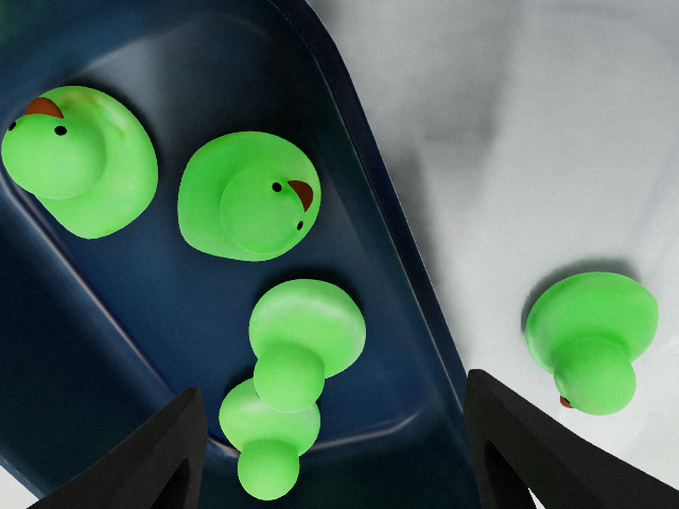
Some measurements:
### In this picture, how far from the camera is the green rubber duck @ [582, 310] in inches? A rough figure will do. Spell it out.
seven inches

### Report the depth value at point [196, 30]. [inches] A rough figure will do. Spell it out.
six inches

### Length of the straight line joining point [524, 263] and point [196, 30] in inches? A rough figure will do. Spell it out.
six inches

